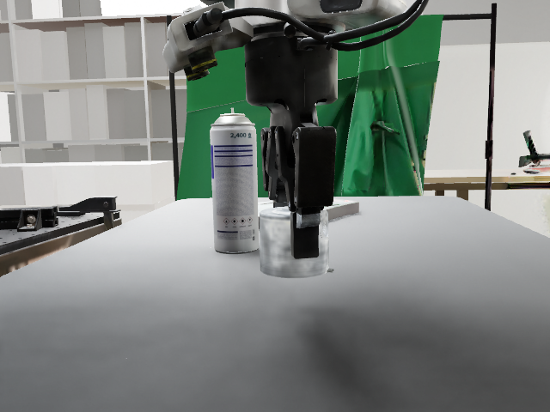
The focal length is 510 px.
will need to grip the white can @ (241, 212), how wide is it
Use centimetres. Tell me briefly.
5.9 cm, roughly.
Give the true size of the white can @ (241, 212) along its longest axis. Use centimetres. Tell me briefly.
Probably 19.0 cm.
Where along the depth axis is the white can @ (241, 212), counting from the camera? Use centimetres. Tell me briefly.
The depth is 65.9 cm.
